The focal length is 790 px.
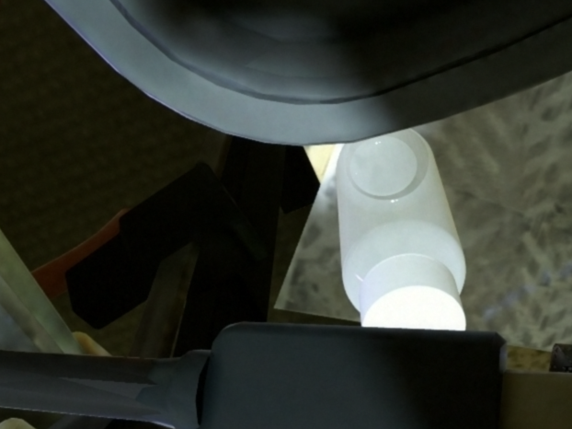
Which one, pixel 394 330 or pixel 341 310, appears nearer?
pixel 394 330

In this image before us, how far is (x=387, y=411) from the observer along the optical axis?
6.6 centimetres

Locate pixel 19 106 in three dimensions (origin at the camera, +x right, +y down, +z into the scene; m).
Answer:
(-0.389, -0.157, 1.196)

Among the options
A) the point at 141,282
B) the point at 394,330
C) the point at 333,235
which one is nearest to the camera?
the point at 394,330

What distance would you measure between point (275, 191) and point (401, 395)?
811 millimetres

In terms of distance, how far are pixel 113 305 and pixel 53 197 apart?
969 mm

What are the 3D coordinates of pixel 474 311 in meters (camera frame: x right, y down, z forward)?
(0.073, 0.038, 0.302)

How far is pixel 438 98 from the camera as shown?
153mm

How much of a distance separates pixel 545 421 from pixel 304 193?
1089mm

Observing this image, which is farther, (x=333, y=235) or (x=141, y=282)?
(x=141, y=282)

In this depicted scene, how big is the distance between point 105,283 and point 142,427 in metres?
0.117

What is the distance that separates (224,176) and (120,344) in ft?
2.328

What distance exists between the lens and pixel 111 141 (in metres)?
1.220

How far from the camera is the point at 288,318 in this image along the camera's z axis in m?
1.376

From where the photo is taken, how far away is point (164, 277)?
1.045ft

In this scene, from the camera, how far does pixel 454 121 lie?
26.3 cm

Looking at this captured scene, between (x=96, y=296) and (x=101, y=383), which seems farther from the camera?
(x=96, y=296)

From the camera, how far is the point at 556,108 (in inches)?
10.27

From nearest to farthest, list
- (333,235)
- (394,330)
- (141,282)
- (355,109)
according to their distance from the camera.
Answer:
(394,330) → (355,109) → (333,235) → (141,282)

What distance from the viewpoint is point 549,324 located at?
0.304 m

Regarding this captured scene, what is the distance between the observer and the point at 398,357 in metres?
0.068

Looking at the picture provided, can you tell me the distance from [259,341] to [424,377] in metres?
0.016

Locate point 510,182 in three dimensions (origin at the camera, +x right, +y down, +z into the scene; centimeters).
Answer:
(7.9, -1.1, 27.5)
